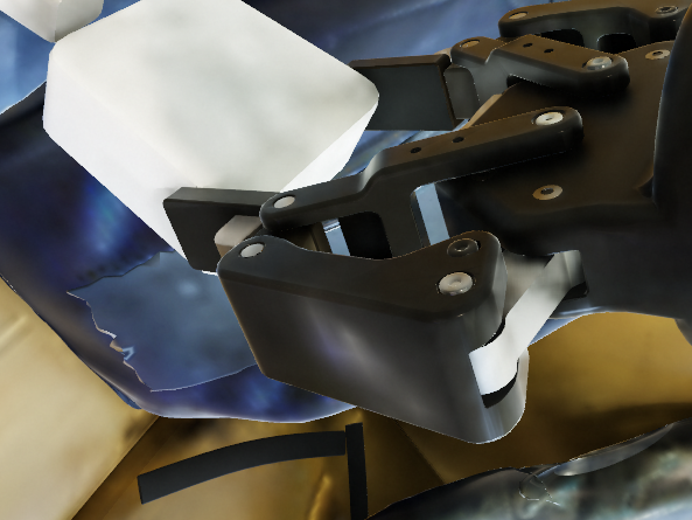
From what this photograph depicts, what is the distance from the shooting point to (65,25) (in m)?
0.247

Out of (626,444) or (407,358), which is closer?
(407,358)

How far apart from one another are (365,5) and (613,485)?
0.397 metres

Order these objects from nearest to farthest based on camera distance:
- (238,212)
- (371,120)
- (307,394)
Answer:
(238,212), (371,120), (307,394)

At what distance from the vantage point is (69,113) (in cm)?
22.5

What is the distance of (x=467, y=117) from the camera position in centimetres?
23.7

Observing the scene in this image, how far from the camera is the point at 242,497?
66.4 centimetres

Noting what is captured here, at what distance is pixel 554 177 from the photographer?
155mm

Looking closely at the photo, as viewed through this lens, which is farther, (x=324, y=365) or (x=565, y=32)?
(x=565, y=32)

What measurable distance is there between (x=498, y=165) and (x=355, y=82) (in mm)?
94

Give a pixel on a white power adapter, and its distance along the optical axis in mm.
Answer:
(147, 131), 212 mm

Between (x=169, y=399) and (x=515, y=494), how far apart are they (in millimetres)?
251

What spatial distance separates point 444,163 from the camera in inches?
6.45

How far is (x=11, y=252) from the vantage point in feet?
1.645

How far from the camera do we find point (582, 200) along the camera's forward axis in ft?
0.477

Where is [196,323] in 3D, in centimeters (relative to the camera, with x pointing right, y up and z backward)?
(-9.0, -3.8, -50.2)

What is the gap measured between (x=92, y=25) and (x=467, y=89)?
4.21 inches

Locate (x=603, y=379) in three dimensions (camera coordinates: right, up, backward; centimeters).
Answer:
(19.3, -8.9, -63.5)
